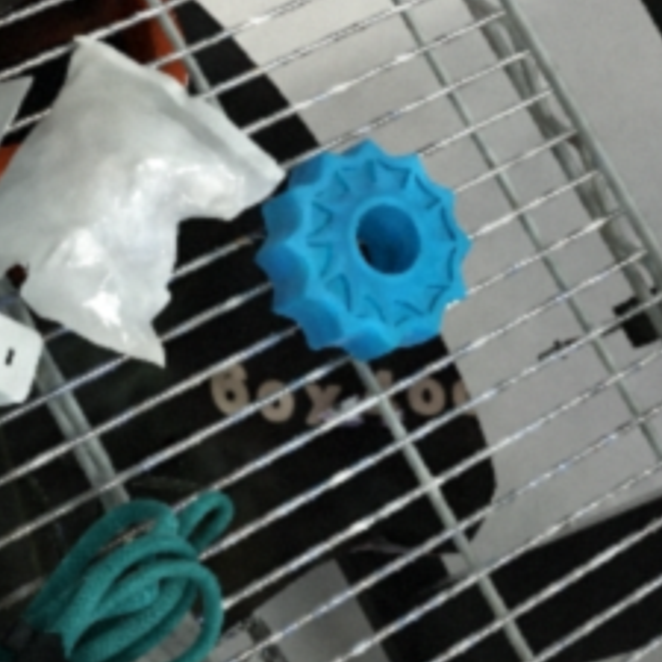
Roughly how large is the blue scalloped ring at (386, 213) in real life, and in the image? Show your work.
Physical size ≈ 8.1 cm
Edge pixels: (326, 150), (400, 346)
Apparent size = √((400 - 326)² + (346 - 150)²) = 210 px
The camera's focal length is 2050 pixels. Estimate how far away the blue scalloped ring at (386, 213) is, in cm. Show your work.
Depth = focal length × physical size / apparent size = 2050 × 8.1 / 210 = 79.1 cm
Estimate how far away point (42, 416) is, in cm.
112.2
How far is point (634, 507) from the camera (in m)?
1.184
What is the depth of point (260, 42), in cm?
166.0
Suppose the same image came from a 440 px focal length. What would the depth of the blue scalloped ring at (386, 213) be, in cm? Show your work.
Depth = focal length × physical size / apparent size = 440 × 8.1 / 210 = 17.0 cm
